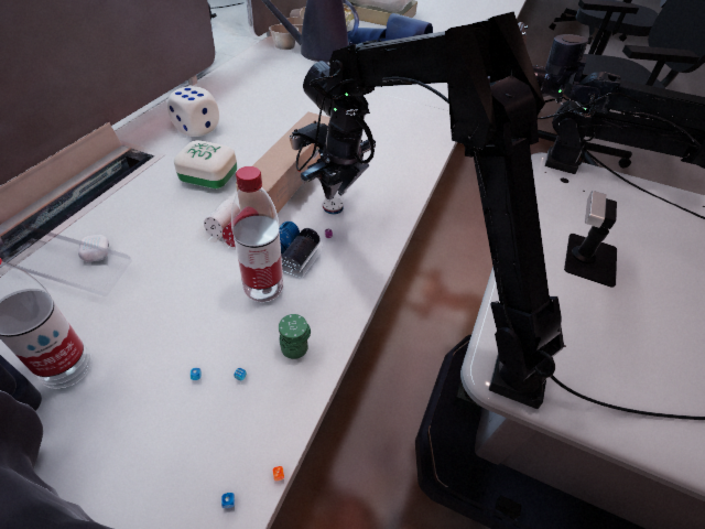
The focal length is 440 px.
Operator: What's the 3D distance the spot at (235, 428) to the clear plastic box near (299, 269)?
Robot: about 10.3 inches
Operator: Is the white die near (188, 115) at a shallower depth than the clear lid near (74, 266)? Write 1 for yes and 0 for no.
Robot: 0
Operator: Camera distance of the spot at (209, 380)?
Robot: about 22.9 inches
Operator: Depth reading at the water bottle near (39, 335)?
Robot: about 19.1 inches
Operator: In the actual world, the white die near (188, 115) is how far from the clear lid near (74, 266)?
Robot: about 16.6 inches
Operator: Which is nearer in depth, the spot at (553, 150) or the clear plastic box near (299, 269)?
Robot: the clear plastic box near (299, 269)
Operator: What's the depth to the spot at (235, 428)?
Robot: about 21.3 inches
